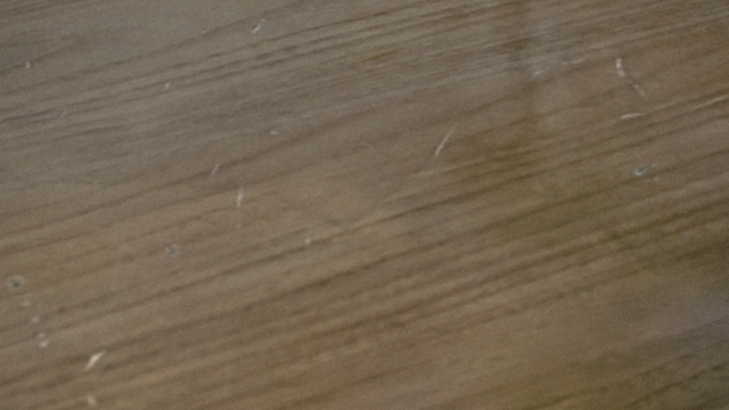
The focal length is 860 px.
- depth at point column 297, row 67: 30.5 cm
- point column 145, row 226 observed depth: 26.2 cm
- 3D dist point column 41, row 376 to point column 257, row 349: 5.8 cm
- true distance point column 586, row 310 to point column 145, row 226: 13.2 cm
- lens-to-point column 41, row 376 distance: 23.0 cm
